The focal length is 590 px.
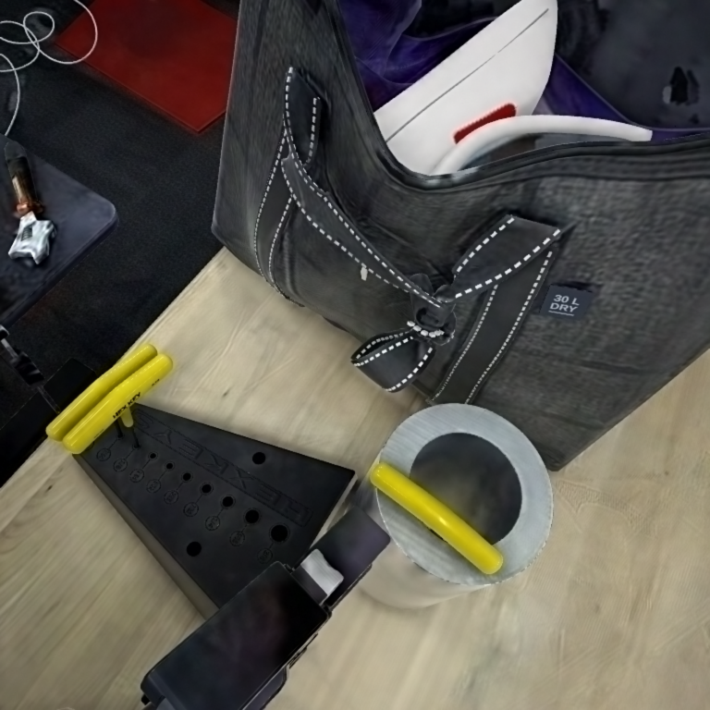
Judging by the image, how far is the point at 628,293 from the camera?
1.013ft

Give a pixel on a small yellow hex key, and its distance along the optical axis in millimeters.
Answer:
(455,528), 293 millimeters

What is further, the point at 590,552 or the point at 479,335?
the point at 590,552

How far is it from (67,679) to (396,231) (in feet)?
1.16

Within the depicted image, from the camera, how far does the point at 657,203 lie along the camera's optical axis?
0.27 metres

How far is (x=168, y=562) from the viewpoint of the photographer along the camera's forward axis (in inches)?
15.88

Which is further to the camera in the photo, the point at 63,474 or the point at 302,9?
the point at 63,474

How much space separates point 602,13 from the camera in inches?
17.48

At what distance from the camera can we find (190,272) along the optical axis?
5.153 ft

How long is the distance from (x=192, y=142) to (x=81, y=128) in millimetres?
322

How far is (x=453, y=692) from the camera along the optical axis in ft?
1.35

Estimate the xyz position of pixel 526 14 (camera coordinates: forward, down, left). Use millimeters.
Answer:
(403, -234, -118)

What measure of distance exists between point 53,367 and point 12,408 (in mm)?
125

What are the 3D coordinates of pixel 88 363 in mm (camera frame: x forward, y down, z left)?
(1408, 21, 640)

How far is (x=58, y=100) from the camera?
178.1 cm

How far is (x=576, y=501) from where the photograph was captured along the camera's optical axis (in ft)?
1.61

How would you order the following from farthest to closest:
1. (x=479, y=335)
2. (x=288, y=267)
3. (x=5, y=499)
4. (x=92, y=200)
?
(x=92, y=200)
(x=5, y=499)
(x=288, y=267)
(x=479, y=335)

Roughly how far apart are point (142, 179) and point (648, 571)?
5.351ft
